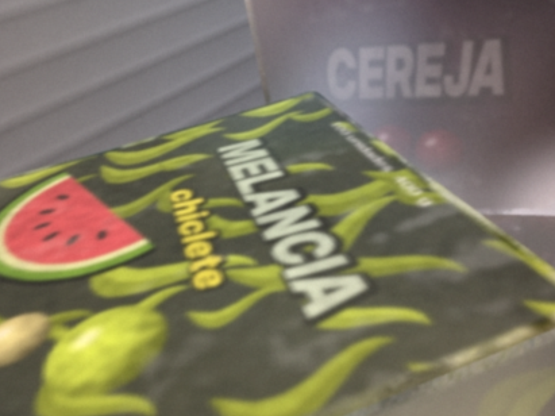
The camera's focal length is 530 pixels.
Measured from the camera, the spot at pixel (236,122) is 180 mm away.
Given the spot at pixel (439,29) and the spot at pixel (351,164), the farther one from the lens is the spot at pixel (439,29).
The camera is separated from the spot at pixel (262,408) by 80 mm.
